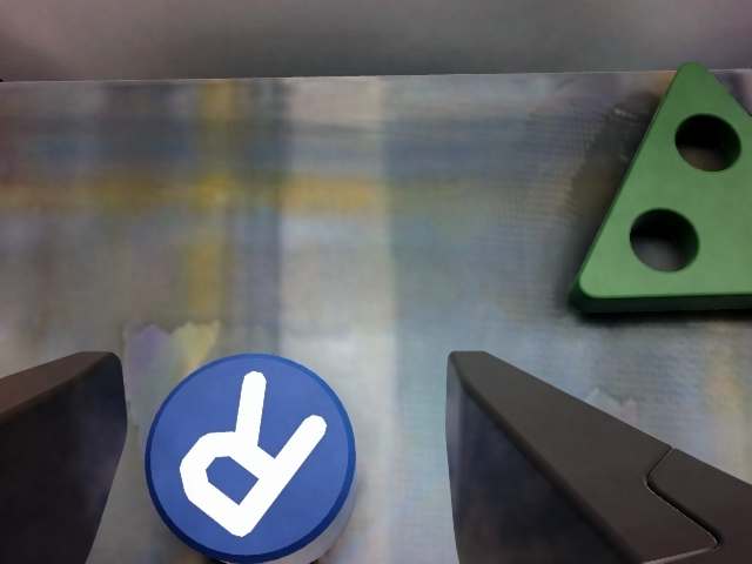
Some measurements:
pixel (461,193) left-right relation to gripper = right
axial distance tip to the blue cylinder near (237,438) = 1.4 centimeters
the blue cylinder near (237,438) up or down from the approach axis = down
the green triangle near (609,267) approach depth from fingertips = 5.2 centimeters
